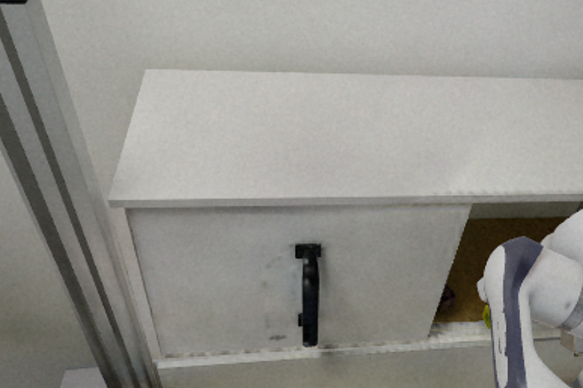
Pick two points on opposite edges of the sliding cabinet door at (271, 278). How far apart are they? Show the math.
Actual span ≈ 49.0 cm
Edge pixels: (144, 281), (447, 276)
Span in pixels = sqrt((447 - 144)^2 + (281 - 276)^2) = 303 px
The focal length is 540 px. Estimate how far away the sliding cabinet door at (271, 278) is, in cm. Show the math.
Distance from the camera = focal length * actual span / span in pixels = 540 * 49.0 / 303 = 87.3 cm
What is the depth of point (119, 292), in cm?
78.9
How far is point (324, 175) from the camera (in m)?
0.79
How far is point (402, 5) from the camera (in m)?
0.97
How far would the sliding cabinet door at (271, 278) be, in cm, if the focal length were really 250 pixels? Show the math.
Distance from the camera = focal length * actual span / span in pixels = 250 * 49.0 / 303 = 40.4 cm
